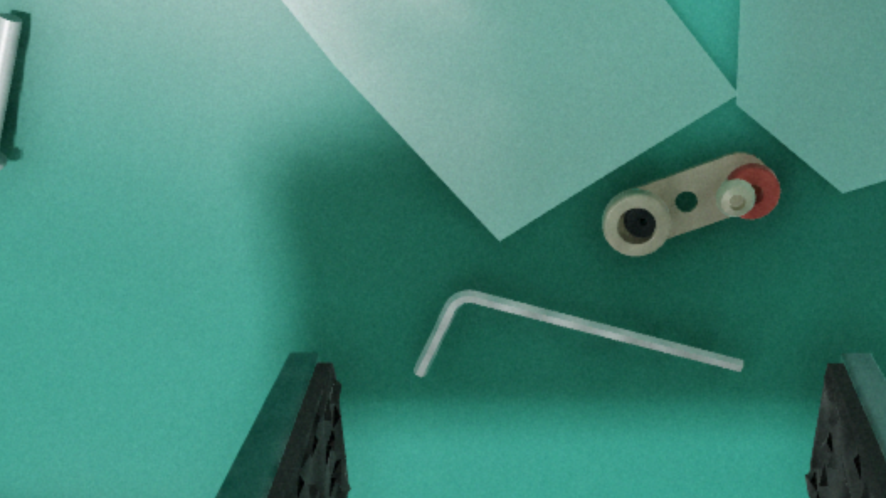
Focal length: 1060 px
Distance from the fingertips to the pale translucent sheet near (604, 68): 0.049m.
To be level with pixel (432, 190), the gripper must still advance 0.022m.
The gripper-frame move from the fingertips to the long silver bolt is 0.077m left, 0.045m up and 0.018m forward.
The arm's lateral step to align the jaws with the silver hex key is 0.015m left.
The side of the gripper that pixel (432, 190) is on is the left.
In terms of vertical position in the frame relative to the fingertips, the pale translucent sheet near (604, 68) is further up.
